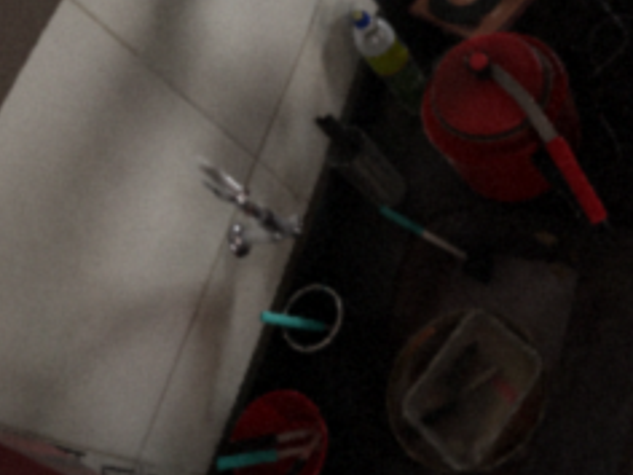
the teal-handled spatula at pixel (473, 267) range from camera: 109.0 cm
the large black burner ring at pixel (438, 4) camera range: 102.8 cm
sensor-to-spot at (430, 210) distance: 103.9 cm
